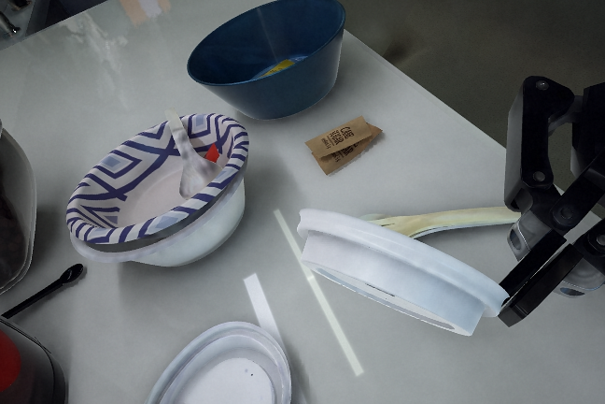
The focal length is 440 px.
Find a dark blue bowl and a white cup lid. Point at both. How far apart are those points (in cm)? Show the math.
Dark blue bowl: at (317, 54), depth ≈ 41.1 cm
White cup lid: at (388, 257), depth ≈ 14.9 cm
Difference across the image ≈ 16.3 cm
Depth difference = 41.1 - 14.9 = 26.2 cm
Straight-line distance = √(difference across the image² + depth difference²) = √(16.3² + 26.2²) = 30.9 cm
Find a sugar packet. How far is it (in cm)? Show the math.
Position in the image: (347, 134)
Edges: (312, 151), (366, 125)
Size in the image = √((366 - 312)² + (151 - 125)²) = 60 px
Real size ≈ 5.7 cm
Depth = focal length · real size / size in the image = 440 · 5.7 / 60 = 41.8 cm
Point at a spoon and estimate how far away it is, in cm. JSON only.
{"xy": [200, 169], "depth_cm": 35.1}
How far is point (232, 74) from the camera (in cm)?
51.9
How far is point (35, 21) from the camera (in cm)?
108.1
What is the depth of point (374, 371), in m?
0.262
